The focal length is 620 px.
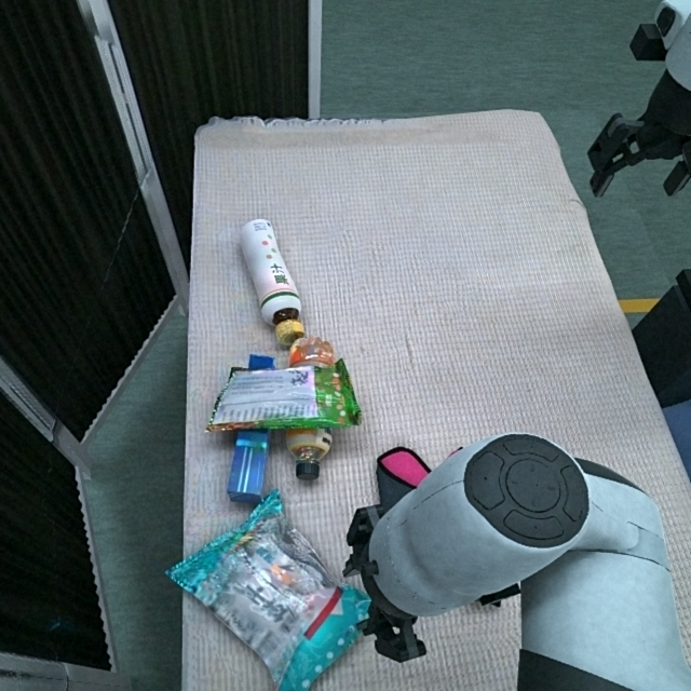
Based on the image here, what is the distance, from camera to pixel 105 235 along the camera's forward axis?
1.254 m

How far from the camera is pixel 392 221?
3.590 ft

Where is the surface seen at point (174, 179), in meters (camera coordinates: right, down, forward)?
(-0.385, -0.373, 1.392)

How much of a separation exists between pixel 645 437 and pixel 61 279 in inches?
41.14

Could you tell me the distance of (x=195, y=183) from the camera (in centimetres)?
110.6

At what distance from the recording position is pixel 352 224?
3.560ft

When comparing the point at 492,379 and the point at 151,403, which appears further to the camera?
the point at 151,403

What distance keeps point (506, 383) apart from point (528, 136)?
0.563 meters

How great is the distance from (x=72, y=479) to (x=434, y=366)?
0.897 m

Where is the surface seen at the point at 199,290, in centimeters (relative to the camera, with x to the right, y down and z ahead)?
(-23.5, -8.8, 99.3)

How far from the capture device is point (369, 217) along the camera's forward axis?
3.593 ft

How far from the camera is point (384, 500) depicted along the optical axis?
2.706 ft

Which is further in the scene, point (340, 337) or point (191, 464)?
point (340, 337)

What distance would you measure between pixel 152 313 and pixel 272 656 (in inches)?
41.42

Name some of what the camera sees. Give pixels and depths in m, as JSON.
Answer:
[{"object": "blue box", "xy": [240, 487], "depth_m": 0.789}, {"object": "green snack bag", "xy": [317, 384], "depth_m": 0.833}, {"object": "white bottle", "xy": [280, 310], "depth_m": 0.925}]

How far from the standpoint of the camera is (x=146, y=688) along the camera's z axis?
1.318 m

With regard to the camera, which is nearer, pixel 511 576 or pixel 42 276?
pixel 511 576

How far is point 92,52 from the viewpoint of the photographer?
1031mm
